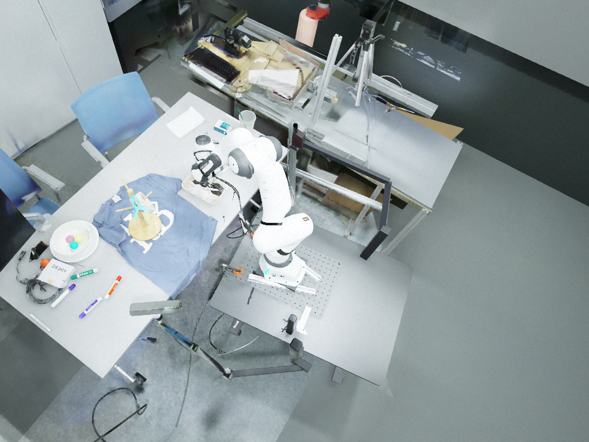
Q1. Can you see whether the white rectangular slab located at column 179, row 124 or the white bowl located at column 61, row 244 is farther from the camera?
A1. The white rectangular slab

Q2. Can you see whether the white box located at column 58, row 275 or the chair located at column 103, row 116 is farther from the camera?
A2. The chair

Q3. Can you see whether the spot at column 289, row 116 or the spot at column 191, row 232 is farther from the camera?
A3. The spot at column 289, row 116

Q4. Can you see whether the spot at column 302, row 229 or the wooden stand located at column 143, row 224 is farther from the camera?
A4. The wooden stand located at column 143, row 224

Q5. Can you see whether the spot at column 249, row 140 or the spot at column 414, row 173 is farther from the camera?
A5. The spot at column 414, row 173

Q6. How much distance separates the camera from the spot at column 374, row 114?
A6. 2.53 meters

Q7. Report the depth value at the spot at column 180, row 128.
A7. 2.21 meters

